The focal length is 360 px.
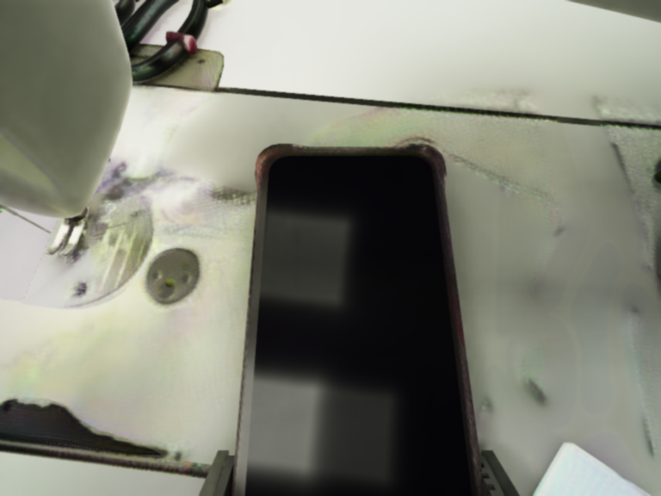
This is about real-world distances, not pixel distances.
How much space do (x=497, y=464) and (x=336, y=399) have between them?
55mm

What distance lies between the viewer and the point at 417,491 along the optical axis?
0.110 m

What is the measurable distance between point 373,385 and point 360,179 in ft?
0.265

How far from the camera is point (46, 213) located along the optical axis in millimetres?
95

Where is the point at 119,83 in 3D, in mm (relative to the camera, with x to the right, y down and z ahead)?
(-57, -45, 97)

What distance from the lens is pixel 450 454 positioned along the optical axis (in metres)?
0.114

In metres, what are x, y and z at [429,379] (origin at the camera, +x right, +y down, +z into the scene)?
(0.033, 0.045, 0.122)

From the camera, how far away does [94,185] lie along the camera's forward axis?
3.83 inches

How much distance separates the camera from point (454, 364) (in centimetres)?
12.4

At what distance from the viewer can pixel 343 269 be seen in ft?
0.448

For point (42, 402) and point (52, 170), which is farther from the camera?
point (42, 402)

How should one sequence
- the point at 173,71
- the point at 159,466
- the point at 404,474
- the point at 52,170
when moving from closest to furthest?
1. the point at 52,170
2. the point at 404,474
3. the point at 159,466
4. the point at 173,71

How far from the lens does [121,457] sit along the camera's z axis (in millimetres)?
136

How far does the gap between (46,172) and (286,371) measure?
0.286 feet

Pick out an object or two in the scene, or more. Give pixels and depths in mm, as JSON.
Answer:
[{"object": "black phone", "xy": [389, 306], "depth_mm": 131}, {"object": "black handled scissors", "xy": [197, 14], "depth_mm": 208}]

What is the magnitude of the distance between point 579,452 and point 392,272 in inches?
3.76

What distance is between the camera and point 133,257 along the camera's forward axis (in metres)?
0.165

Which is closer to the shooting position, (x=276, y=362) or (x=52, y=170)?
(x=52, y=170)
